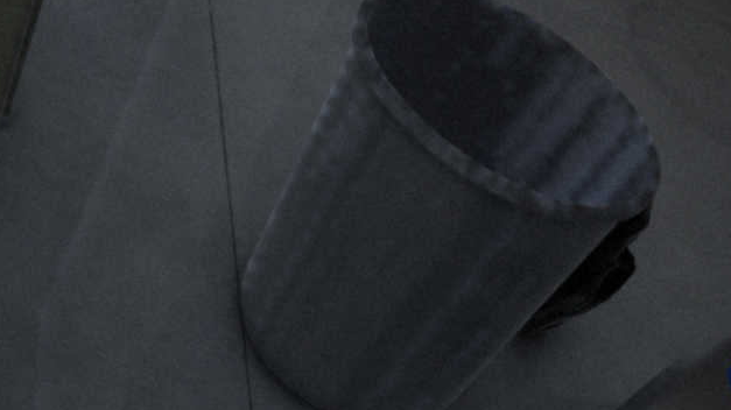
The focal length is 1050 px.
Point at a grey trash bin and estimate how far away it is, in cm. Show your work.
Location: (444, 113)
Edges: (258, 352), (566, 41)
Apparent span = sqrt((566 - 258)^2 + (352 - 41)^2) = 438 px
True span: about 31.5 cm
Depth = focal length * true span / apparent span = 1050 * 31.5 / 438 = 75.5 cm
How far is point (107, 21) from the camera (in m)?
0.96
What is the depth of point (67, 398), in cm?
65.3
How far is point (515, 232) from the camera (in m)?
0.62
